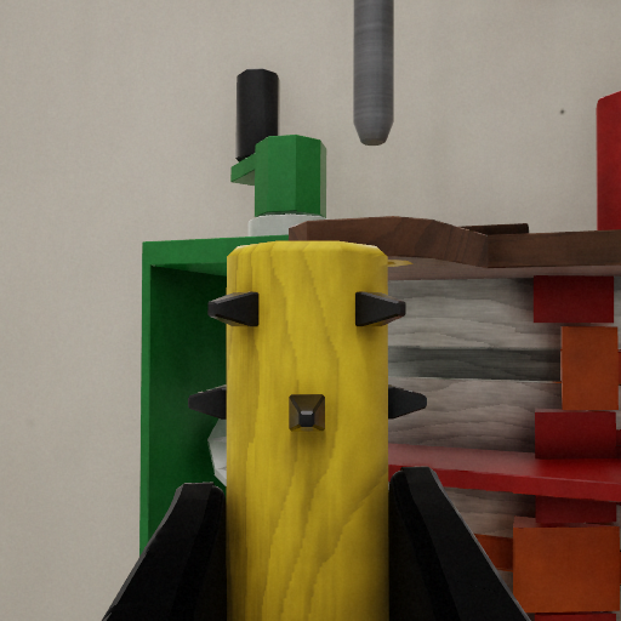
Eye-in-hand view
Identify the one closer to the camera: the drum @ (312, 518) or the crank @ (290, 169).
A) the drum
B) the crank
A
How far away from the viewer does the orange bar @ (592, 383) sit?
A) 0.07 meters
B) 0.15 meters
B
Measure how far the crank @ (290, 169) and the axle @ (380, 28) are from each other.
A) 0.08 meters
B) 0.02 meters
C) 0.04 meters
A
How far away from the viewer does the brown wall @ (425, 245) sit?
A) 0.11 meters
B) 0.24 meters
A
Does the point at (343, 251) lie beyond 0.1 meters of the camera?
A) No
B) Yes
A
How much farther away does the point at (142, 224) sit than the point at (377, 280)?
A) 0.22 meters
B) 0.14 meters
A
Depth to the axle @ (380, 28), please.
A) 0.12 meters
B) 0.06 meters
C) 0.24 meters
A
